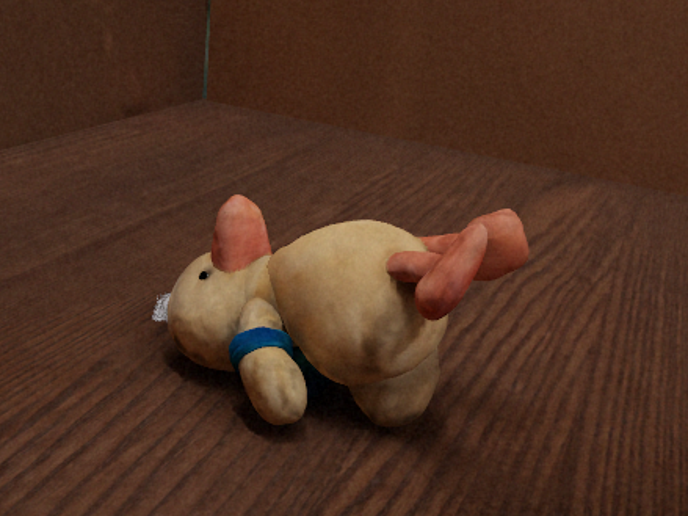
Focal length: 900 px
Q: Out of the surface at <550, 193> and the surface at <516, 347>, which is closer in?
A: The surface at <516, 347>.
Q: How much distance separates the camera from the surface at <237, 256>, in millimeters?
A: 363 mm.
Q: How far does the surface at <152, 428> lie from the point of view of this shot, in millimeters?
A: 332 mm.
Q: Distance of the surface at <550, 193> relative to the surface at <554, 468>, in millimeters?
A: 420 mm.
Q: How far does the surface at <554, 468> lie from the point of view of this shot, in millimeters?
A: 338 mm.
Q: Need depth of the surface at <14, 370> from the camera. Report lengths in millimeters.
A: 361 mm.
